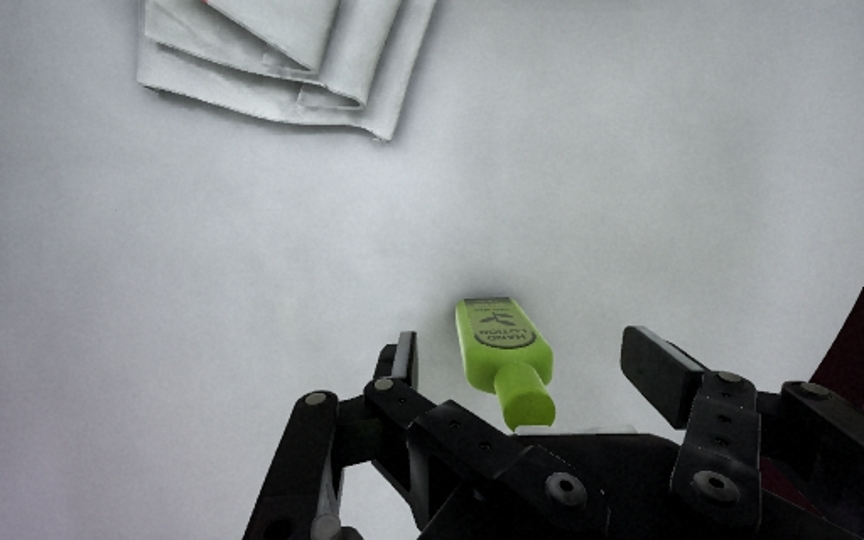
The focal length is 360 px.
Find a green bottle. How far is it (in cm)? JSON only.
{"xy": [483, 323], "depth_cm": 19.8}
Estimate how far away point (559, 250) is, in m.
0.239
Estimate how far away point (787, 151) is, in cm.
22.4
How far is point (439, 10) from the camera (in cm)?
20.7
